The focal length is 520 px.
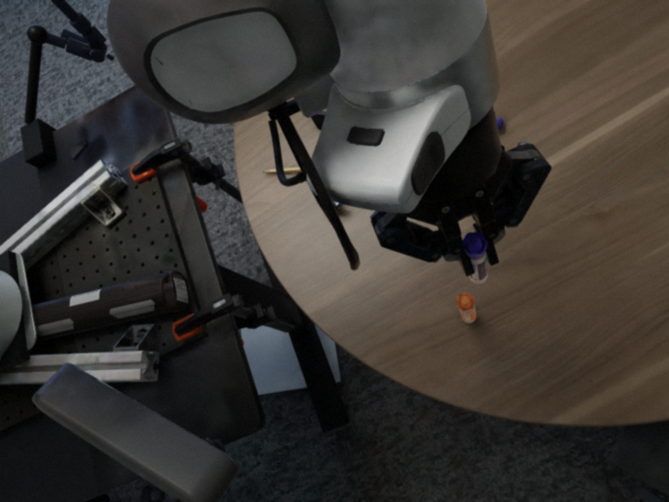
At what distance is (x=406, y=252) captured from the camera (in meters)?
0.400

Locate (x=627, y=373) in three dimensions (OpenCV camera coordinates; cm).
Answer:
(33.0, 13.9, 59.7)

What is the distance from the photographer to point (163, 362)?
72.0 cm

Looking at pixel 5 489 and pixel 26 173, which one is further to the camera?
pixel 26 173

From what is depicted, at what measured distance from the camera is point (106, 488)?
0.696 meters

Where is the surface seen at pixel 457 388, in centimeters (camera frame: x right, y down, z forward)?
(15.1, 16.9, 64.1)

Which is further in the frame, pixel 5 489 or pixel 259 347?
pixel 259 347

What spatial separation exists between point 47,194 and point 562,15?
845 mm

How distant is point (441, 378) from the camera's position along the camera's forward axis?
649 mm

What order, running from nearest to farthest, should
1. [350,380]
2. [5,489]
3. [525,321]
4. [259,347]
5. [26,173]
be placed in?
1. [525,321]
2. [5,489]
3. [26,173]
4. [350,380]
5. [259,347]

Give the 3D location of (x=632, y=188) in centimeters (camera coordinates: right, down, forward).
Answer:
(36.3, -7.6, 64.5)

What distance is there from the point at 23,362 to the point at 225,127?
1162mm

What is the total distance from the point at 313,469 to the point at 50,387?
109.9 centimetres

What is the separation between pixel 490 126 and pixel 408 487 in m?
1.189

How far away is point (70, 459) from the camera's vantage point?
0.722m

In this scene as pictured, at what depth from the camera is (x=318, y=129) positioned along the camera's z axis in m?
0.788

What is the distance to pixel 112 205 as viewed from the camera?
2.595 ft

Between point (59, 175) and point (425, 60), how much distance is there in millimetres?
801

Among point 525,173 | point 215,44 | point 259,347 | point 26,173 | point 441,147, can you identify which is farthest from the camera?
point 259,347

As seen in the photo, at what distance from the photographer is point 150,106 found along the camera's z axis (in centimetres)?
84.4

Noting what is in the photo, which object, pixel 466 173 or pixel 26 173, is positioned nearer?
pixel 466 173

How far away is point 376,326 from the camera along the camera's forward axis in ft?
2.255

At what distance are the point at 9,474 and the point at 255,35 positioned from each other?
80.3 centimetres
